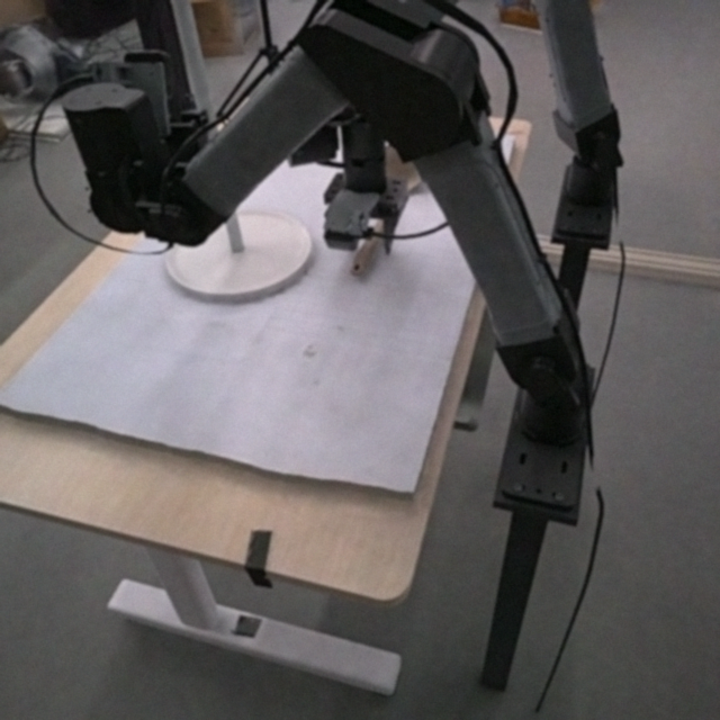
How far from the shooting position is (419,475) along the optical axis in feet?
2.339

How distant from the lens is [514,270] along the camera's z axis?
575mm

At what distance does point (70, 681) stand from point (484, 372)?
0.915 meters

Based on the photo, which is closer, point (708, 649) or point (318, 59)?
point (318, 59)

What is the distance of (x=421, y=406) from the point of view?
2.547 ft

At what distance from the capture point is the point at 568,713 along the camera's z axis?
44.81 inches

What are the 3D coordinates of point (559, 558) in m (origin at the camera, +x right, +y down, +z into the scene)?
(0.386, 0.384, 1.340)

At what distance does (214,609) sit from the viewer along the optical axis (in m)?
1.158

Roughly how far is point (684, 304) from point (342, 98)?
161.3 centimetres

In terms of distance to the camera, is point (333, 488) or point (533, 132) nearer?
point (333, 488)

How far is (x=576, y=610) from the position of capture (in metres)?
0.891

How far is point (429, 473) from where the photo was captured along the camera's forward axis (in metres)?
0.734

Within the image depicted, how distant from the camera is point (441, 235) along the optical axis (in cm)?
101.6

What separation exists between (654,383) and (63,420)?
135.6 cm

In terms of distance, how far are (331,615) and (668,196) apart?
1745 millimetres

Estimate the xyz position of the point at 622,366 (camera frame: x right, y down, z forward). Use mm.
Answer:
(645, 15, 1703)
